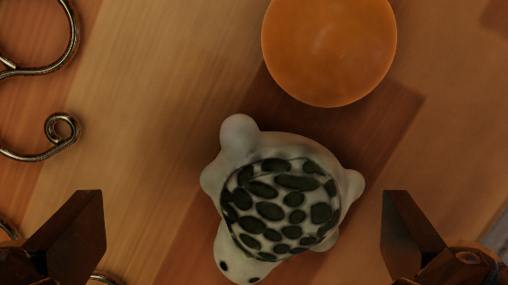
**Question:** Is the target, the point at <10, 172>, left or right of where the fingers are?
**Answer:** Left.

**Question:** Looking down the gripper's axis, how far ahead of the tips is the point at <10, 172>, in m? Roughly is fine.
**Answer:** 0.03 meters.

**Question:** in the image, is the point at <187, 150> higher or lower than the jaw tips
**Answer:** Higher.

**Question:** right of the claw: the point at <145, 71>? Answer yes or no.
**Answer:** No.

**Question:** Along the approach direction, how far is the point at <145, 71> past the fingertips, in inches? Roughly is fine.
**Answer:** 1 inch.

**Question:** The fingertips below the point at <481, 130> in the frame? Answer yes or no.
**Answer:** Yes.

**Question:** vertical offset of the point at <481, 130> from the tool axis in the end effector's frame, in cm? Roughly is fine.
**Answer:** 2 centimeters up.

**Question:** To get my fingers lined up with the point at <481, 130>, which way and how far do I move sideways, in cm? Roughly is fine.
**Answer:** 9 centimeters right.

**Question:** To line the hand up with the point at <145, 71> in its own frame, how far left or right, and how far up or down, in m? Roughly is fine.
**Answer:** 0.04 meters left, then 0.04 meters up.

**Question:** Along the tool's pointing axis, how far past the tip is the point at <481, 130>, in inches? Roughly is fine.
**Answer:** 1 inch.

